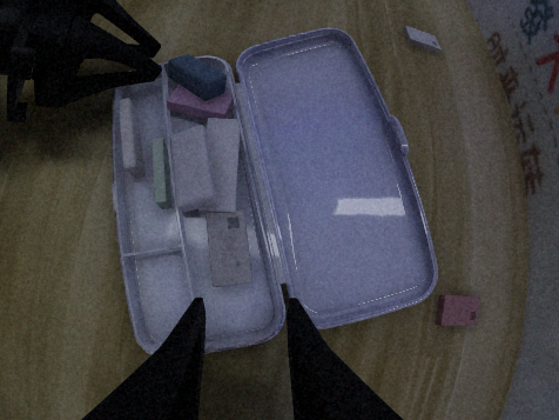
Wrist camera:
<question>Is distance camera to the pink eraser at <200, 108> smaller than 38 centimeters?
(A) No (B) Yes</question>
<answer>B</answer>
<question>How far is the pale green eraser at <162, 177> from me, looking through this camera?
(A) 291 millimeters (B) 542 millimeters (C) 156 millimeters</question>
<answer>C</answer>
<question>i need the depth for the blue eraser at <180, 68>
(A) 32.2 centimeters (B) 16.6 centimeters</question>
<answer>B</answer>
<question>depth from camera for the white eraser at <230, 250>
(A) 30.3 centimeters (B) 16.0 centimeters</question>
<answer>B</answer>
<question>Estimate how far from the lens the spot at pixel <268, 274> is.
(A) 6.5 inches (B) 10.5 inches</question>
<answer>A</answer>
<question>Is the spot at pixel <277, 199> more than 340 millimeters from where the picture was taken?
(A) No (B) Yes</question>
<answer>A</answer>
